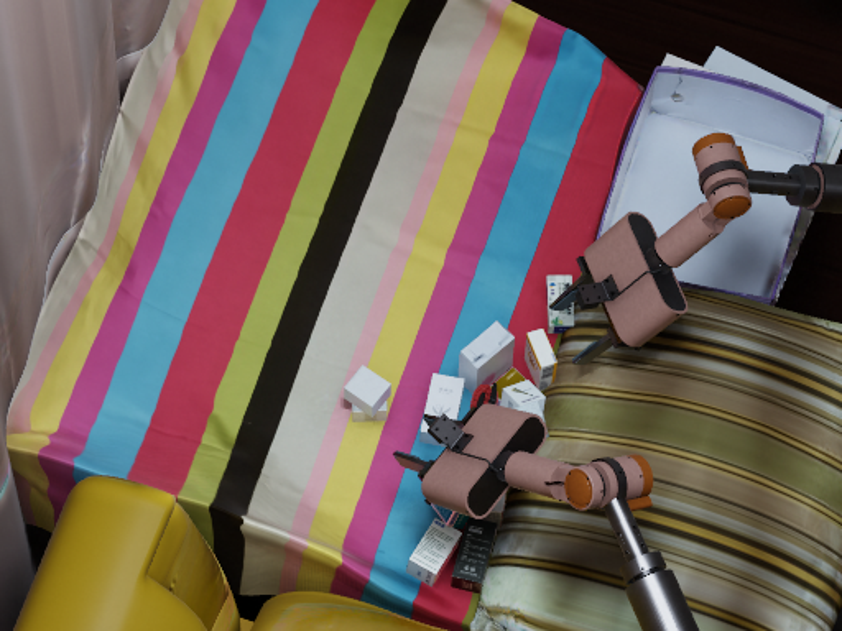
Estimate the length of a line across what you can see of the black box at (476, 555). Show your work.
Real size ~ 3.9 cm
Edges: (459, 551), (490, 559)
Size in the image = sqrt((490 - 459)**2 + (559 - 551)**2) = 32 px
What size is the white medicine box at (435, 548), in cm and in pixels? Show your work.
Real size ~ 7.3 cm
Edges: (417, 578), (449, 527)
Size in the image = sqrt((449 - 417)**2 + (578 - 527)**2) = 60 px
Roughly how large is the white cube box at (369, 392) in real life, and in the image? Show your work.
Real size ~ 5.2 cm
Edges: (350, 379), (384, 402)
Size in the image = sqrt((384 - 350)**2 + (402 - 379)**2) = 41 px
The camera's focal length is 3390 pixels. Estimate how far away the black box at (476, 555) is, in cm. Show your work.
Distance from the camera = focal length * real size / size in the image = 3390 * 3.9 / 32 = 413.2 cm
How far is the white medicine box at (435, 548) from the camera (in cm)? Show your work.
Distance from the camera = focal length * real size / size in the image = 3390 * 7.3 / 60 = 412.4 cm
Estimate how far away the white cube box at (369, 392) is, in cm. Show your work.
Distance from the camera = focal length * real size / size in the image = 3390 * 5.2 / 41 = 430.0 cm
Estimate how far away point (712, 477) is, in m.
4.154
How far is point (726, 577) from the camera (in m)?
4.119
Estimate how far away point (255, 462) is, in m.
4.229
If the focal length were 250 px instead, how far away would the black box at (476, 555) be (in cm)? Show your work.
Distance from the camera = focal length * real size / size in the image = 250 * 3.9 / 32 = 30.5 cm
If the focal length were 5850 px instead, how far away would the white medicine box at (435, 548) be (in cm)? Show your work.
Distance from the camera = focal length * real size / size in the image = 5850 * 7.3 / 60 = 711.8 cm
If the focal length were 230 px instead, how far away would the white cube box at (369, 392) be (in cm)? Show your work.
Distance from the camera = focal length * real size / size in the image = 230 * 5.2 / 41 = 29.2 cm
